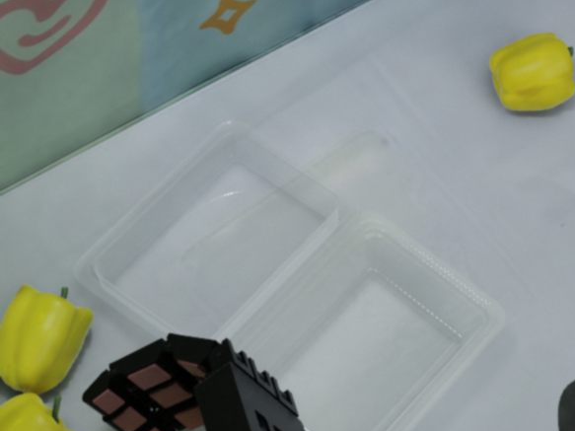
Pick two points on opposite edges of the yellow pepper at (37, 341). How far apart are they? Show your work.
Actual size ≈ 10.1 cm
Opposite edges: (13, 389), (65, 287)
Size in the image = √((65 − 13)² + (389 − 287)²) = 114 px
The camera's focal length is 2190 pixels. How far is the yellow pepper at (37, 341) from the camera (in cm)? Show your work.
Depth = focal length × actual size ÷ size in the image = 2190 × 10.1 ÷ 114 = 194.0 cm
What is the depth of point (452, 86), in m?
2.196
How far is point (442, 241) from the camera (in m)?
2.104
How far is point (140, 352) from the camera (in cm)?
187.3
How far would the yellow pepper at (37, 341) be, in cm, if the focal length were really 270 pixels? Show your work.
Depth = focal length × actual size ÷ size in the image = 270 × 10.1 ÷ 114 = 23.9 cm
